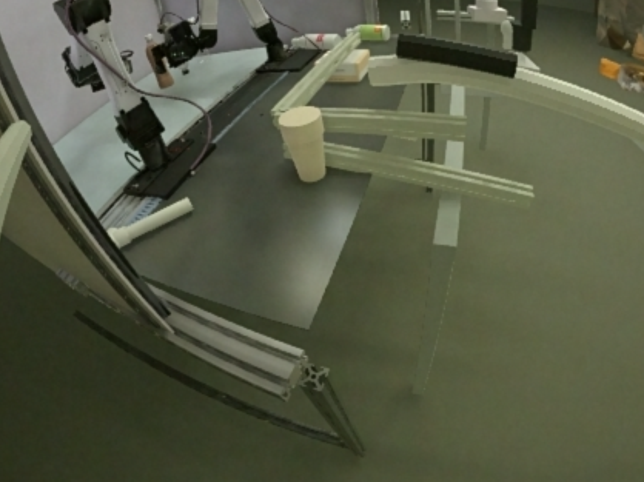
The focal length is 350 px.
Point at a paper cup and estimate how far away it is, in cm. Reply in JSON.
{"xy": [304, 145], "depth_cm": 53.0}
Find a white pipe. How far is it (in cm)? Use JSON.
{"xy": [161, 216], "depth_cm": 54.8}
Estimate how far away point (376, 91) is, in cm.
82.9
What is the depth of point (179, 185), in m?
0.645
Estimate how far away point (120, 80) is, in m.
0.572
